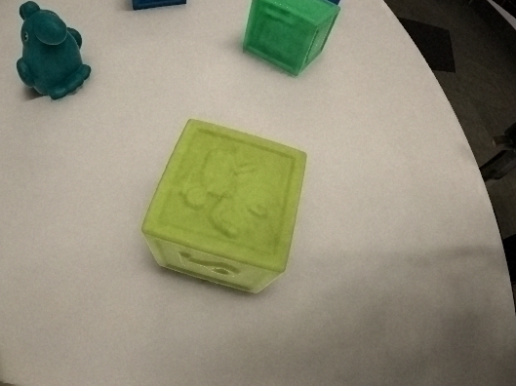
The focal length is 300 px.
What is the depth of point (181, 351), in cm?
13.7
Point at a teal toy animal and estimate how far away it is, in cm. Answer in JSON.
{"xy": [54, 55], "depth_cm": 15.1}
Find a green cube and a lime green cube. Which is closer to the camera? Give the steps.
Green cube: at (293, 44), depth ~ 19.5 cm
Lime green cube: at (218, 182), depth ~ 11.2 cm
Compare the depths: 11.2 < 19.5
Closer to the camera: lime green cube
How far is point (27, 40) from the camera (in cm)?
13.2
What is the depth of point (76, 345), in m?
0.127
